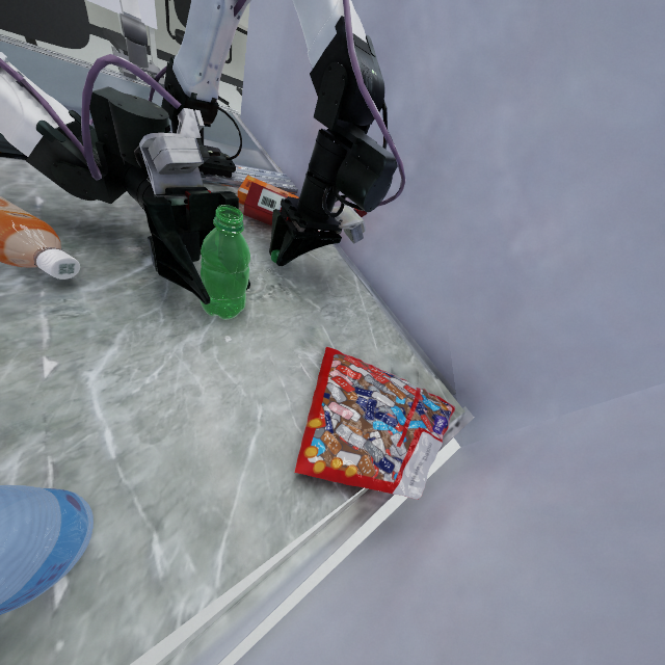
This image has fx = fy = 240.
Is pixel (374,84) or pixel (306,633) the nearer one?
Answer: Pixel (306,633).
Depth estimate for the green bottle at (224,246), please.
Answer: Roughly 27.4 cm.
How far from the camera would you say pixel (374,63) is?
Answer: Roughly 29.4 cm.
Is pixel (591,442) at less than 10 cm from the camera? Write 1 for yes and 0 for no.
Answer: 0
